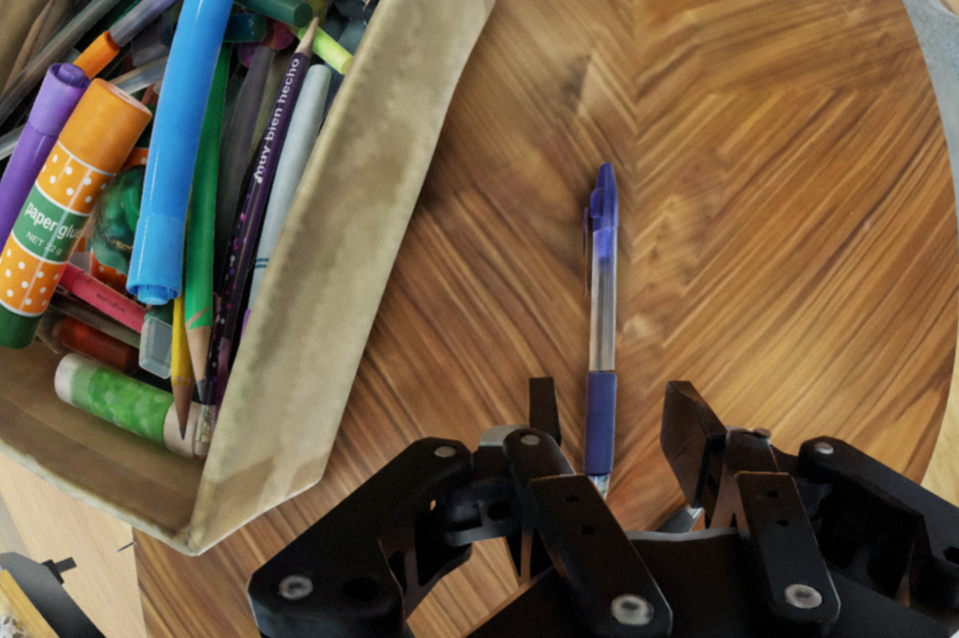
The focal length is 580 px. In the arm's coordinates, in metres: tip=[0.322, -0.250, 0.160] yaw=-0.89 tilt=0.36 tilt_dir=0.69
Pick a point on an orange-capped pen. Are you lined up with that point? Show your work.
Orange-capped pen: at (155, 2)
Where the gripper would land: (583, 397)
Gap right in the image ≈ -0.163 m
Gap up in the image ≈ 0.139 m
Image right, in the arm's axes = (cos(yaw), sin(yaw)) = (cos(-0.89), sin(-0.89)) = (0.629, -0.777)
Image up, in the arm's axes = (-sin(yaw), cos(yaw)) = (0.777, 0.629)
Move = gap right · image right + gap up · image up = -0.163 · (0.629, -0.777) + 0.139 · (0.777, 0.629) = (0.005, 0.214) m
Target = tip + move = (0.322, -0.250) + (0.005, 0.214) = (0.327, -0.036) m
Length of the move = √(0.005² + 0.214²) = 0.214 m
Lined up (within 0.02 m)? 0.214 ≥ 0.02, so no
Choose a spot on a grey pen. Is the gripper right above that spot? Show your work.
Grey pen: at (250, 107)
Where the gripper would land: (583, 397)
Gap right in the image ≈ -0.123 m
Gap up in the image ≈ 0.098 m
Image right, in the arm's axes = (cos(yaw), sin(yaw)) = (cos(-0.89), sin(-0.89)) = (0.629, -0.777)
Image up, in the arm's axes = (-sin(yaw), cos(yaw)) = (0.777, 0.629)
Move = gap right · image right + gap up · image up = -0.123 · (0.629, -0.777) + 0.098 · (0.777, 0.629) = (-0.001, 0.157) m
Target = tip + move = (0.322, -0.250) + (-0.001, 0.157) = (0.321, -0.093) m
Length of the move = √((-0.001)² + 0.157²) = 0.157 m
Lined up (within 0.02 m)? 0.157 ≥ 0.02, so no
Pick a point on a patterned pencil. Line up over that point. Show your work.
Patterned pencil: at (276, 137)
Where the gripper would land: (583, 397)
Gap right in the image ≈ -0.109 m
Gap up in the image ≈ 0.085 m
Image right, in the arm's axes = (cos(yaw), sin(yaw)) = (cos(-0.89), sin(-0.89)) = (0.629, -0.777)
Image up, in the arm's axes = (-sin(yaw), cos(yaw)) = (0.777, 0.629)
Move = gap right · image right + gap up · image up = -0.109 · (0.629, -0.777) + 0.085 · (0.777, 0.629) = (-0.003, 0.138) m
Target = tip + move = (0.322, -0.250) + (-0.003, 0.138) = (0.319, -0.112) m
Length of the move = √((-0.003)² + 0.138²) = 0.138 m
Lined up before the move (within 0.02 m)? 0.138 ≥ 0.02, so no
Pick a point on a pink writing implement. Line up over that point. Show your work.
Pink writing implement: at (111, 301)
Where the gripper would land: (583, 397)
Gap right in the image ≈ -0.175 m
Gap up in the image ≈ 0.030 m
Image right, in the arm's axes = (cos(yaw), sin(yaw)) = (cos(-0.89), sin(-0.89)) = (0.629, -0.777)
Image up, in the arm's axes = (-sin(yaw), cos(yaw)) = (0.777, 0.629)
Move = gap right · image right + gap up · image up = -0.175 · (0.629, -0.777) + 0.030 · (0.777, 0.629) = (-0.087, 0.155) m
Target = tip + move = (0.322, -0.250) + (-0.087, 0.155) = (0.235, -0.095) m
Length of the move = √((-0.087)² + 0.155²) = 0.178 m
Lined up before the move (within 0.02 m)? 0.178 ≥ 0.02, so no
